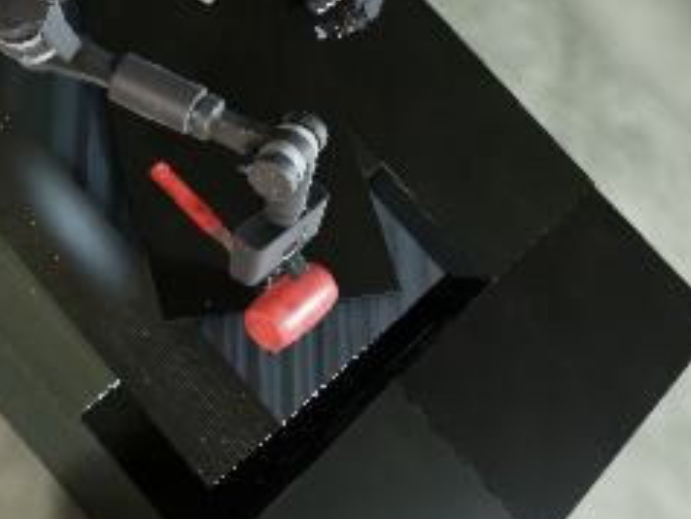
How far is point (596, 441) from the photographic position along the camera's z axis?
2305 millimetres

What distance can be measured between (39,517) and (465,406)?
0.869 m

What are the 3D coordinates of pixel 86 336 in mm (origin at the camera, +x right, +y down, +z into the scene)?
(-414, 125, 1912)

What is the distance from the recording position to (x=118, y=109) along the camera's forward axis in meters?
1.743

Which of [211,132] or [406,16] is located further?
[406,16]

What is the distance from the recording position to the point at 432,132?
2.439 metres

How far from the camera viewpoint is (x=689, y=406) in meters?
3.259

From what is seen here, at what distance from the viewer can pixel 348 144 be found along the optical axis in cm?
191.3

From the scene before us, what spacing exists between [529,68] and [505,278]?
4.258 ft

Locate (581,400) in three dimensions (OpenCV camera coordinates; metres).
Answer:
(0.425, 0.259, 2.329)

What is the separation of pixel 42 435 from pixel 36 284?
0.480 metres

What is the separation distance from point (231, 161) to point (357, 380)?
0.808 m

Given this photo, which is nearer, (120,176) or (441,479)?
(120,176)

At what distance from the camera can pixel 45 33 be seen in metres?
1.312

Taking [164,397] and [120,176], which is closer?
[120,176]

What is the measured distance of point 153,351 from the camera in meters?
1.798

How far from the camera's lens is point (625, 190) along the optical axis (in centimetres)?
348.0
